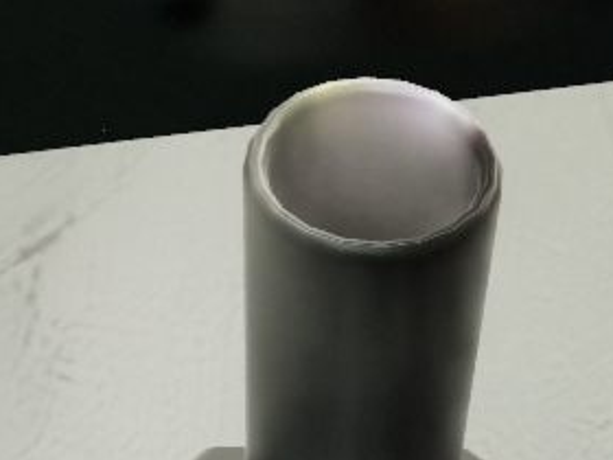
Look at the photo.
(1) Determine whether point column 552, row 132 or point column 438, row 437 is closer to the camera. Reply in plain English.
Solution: The nearer one is point column 438, row 437.
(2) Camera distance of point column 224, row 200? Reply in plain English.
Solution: Estimated at 0.857 metres.
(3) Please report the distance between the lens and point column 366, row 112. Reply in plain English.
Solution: Roughly 0.074 metres.
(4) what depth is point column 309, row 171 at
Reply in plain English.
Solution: That's 0.076 metres.
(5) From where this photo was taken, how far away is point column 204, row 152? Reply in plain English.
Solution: It's 0.876 metres away.
